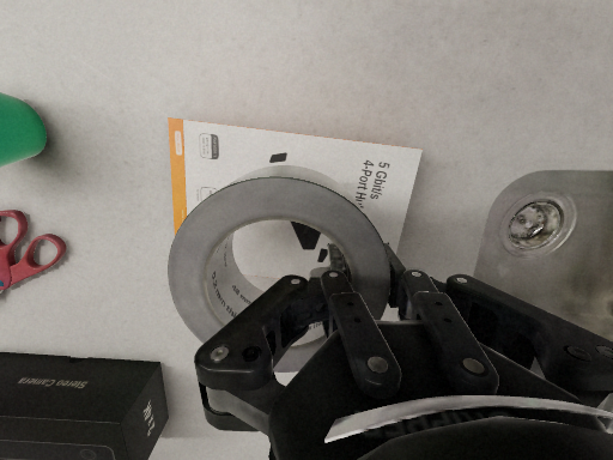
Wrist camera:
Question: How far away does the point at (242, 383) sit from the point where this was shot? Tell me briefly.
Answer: Roughly 0.08 meters.

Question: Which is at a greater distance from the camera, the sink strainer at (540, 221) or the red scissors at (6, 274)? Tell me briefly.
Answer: It's the sink strainer.

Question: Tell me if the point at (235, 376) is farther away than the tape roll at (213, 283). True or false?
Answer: False.

